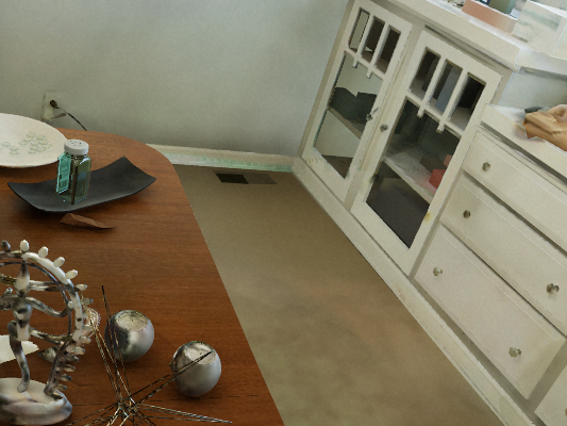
spatial distance the dark long tray near (x=113, y=177) to the container near (x=66, y=178) - 15 centimetres
the dark long tray near (x=113, y=177) vs the metal ornament near (x=7, y=398) farther - the dark long tray
the ball ornament near (x=189, y=387) / the silver sphere near (x=132, y=317) distance - 12 centimetres
the silver sphere near (x=132, y=317)/the wire star ornament near (x=130, y=396) farther from lens - the silver sphere
nearer the camera, the ball ornament near (x=189, y=387) or the container near (x=66, y=178) - the ball ornament
